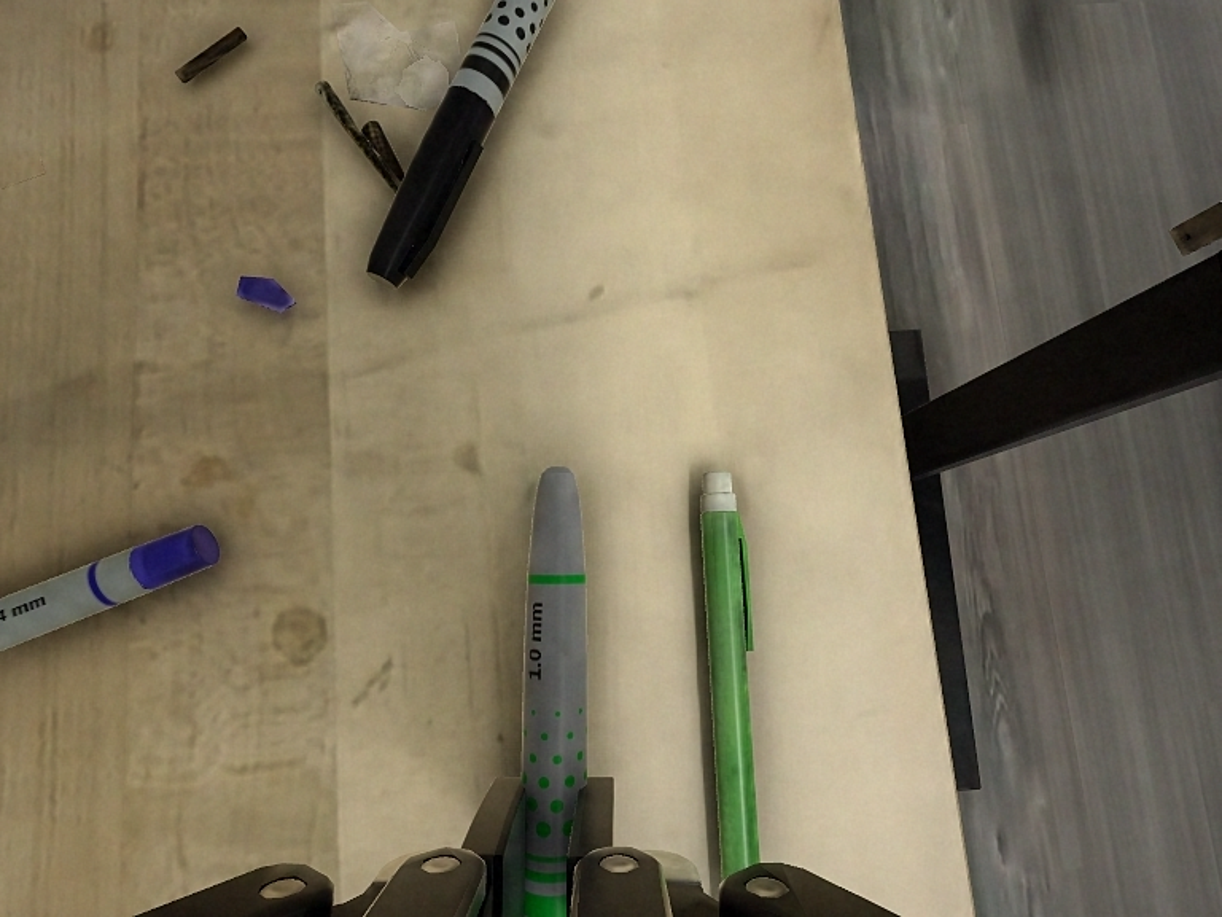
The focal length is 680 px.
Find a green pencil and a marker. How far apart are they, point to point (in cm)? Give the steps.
Green pencil: at (743, 850), depth ≈ 14.0 cm
Marker: at (565, 575), depth ≈ 12.9 cm
Offset across the image ≈ 6.9 cm
Depth offset = 14.0 − 12.9 = 1.1 cm
Total distance = √(offset across the image² + depth offset²) = √(6.9² + 1.1²) = 7.0 cm
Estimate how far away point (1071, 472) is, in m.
1.107
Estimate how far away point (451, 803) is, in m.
0.149
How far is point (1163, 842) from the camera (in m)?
1.022
